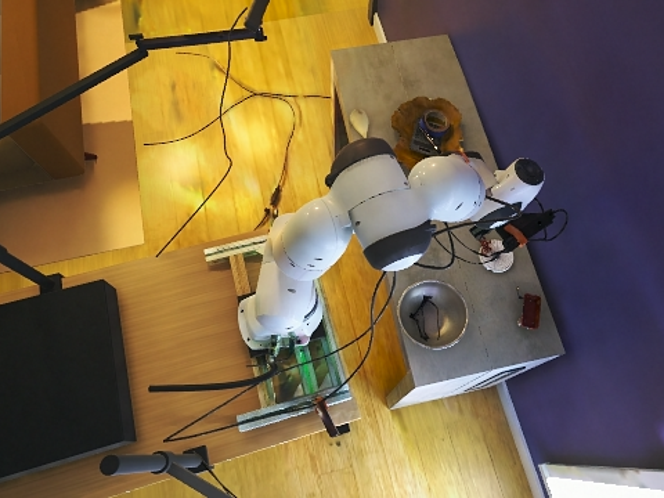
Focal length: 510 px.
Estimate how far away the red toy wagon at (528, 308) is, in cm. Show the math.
Physical size ≈ 10.1 cm
Edge pixels: (528, 293), (528, 327)
Apparent size = 327 − 293 = 34 px
Distance = focal length × physical size / apparent size = 510 × 10.1 / 34 = 151.5 cm
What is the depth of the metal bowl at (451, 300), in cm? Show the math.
Physical size ≈ 19.8 cm
Edge pixels: (397, 314), (468, 314)
Apparent size = 468 − 397 = 71 px
Distance = focal length × physical size / apparent size = 510 × 19.8 / 71 = 142.2 cm
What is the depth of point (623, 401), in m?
1.270
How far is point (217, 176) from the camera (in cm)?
245.4
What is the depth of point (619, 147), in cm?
107.9
